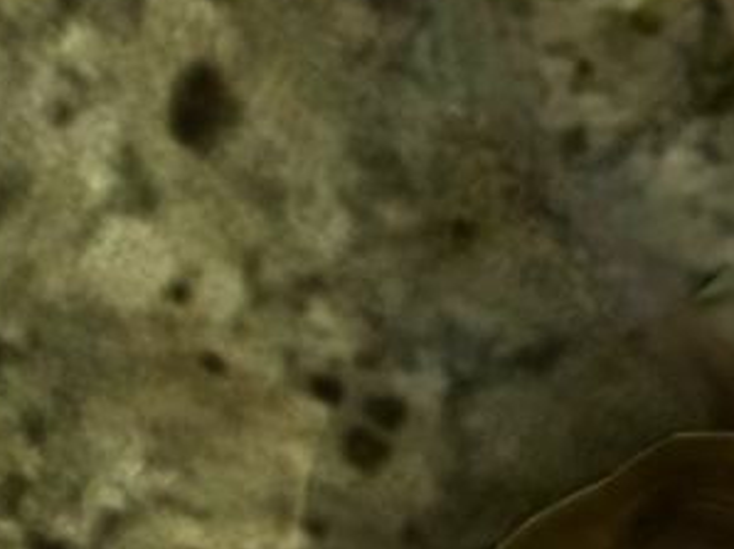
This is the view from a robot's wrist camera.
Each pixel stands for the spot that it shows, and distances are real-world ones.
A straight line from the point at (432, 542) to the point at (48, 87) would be 65 mm long.
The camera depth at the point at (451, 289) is 179 mm.
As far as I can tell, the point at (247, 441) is 196 mm from the camera.
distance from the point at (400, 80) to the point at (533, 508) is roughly 50 mm
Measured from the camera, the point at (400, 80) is 172 mm away.
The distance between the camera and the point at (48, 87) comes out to 186 mm.
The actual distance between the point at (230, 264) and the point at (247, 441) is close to 22 mm.
